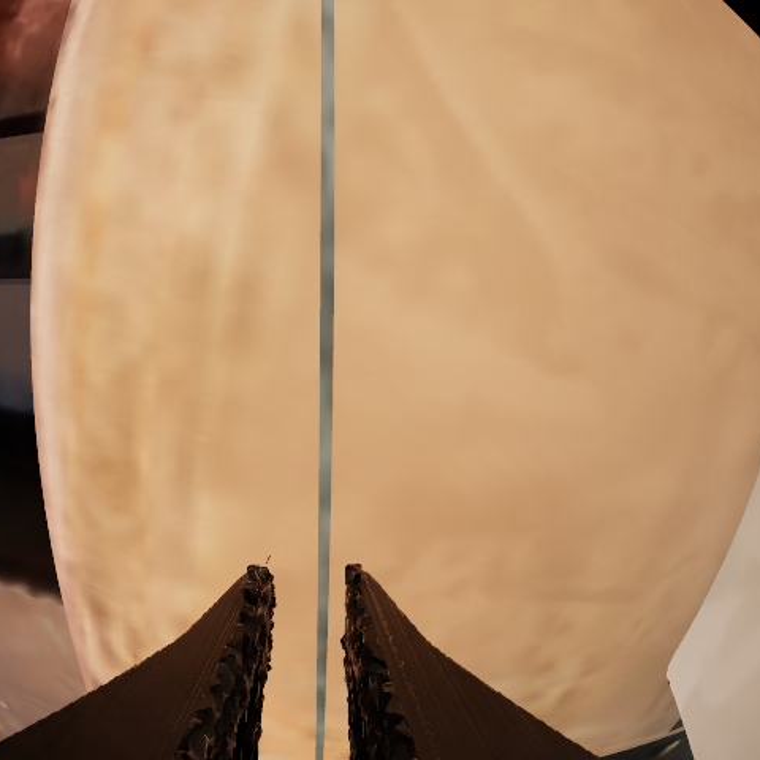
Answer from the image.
[INFO] the point at [756, 488] left or right of hand: right
[INFO] the thin grey rod at [328, 317] forward separation from the jaw tips along the tool axis (cm): 1
[INFO] sensor-to-point at [331, 7] distance (cm): 7
[INFO] offset from gripper axis to the thin grey rod at [328, 317] (cm; use signs: + is left and down): +0, -6
[INFO] the point at [326, 453] position wrt fingertips (cm; positive means left and down and forward): +0, -3, +1
[INFO] vertical error from the gripper's centerline to the point at [331, 7], wrist view (cm; count down as positive): -12
